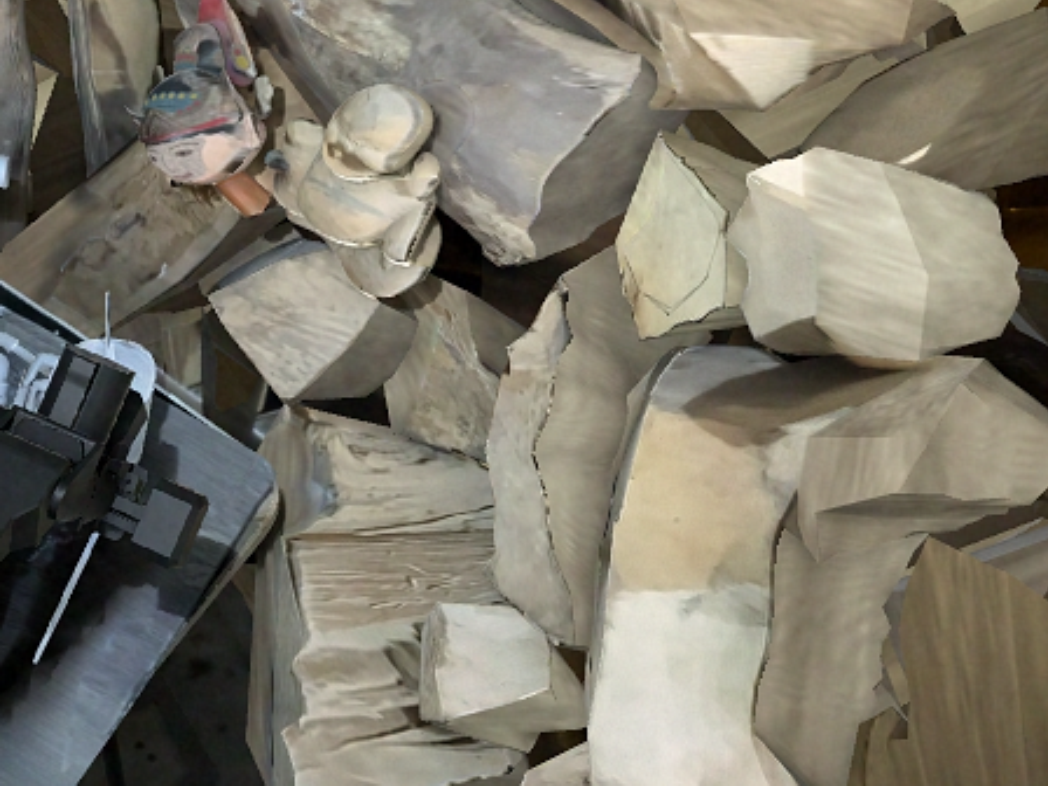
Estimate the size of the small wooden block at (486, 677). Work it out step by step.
Physical size ≈ 13.1 cm
Edges: (418, 673), (582, 683)
Size in the image = √((582 − 418)² + (683 − 673)²) = 164 px
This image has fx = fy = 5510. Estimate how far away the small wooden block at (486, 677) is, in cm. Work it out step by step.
Distance = focal length × physical size ÷ size in the image = 5510 × 13.1 ÷ 164 = 440.1 cm
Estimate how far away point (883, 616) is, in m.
4.379
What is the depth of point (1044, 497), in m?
4.430
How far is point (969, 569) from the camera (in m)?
4.310
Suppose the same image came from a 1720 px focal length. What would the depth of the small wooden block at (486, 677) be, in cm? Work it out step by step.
Distance = focal length × physical size ÷ size in the image = 1720 × 13.1 ÷ 164 = 137.4 cm
